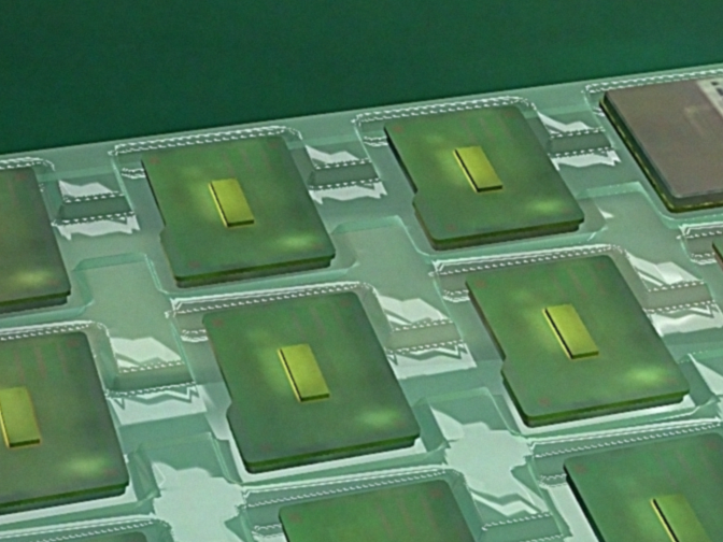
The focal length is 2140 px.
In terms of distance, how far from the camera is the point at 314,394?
29.0 centimetres

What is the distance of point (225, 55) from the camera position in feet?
1.237

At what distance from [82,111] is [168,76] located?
0.059 ft

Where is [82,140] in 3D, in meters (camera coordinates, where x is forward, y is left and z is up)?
(0.355, 0.046, 0.022)

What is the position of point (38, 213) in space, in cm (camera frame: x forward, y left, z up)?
(31.8, 4.8, 0.9)

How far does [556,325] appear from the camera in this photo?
305mm

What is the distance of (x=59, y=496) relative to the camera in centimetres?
27.4

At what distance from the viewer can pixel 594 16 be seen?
394 millimetres

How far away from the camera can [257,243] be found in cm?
31.6

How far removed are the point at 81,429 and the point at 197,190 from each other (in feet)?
0.181

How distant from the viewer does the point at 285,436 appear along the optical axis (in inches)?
11.20

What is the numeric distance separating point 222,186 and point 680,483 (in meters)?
0.087

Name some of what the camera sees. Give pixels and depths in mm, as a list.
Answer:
- grey circuit module (696, 150): 340 mm

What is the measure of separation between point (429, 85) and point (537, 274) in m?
0.069

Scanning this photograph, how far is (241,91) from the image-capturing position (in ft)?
1.209
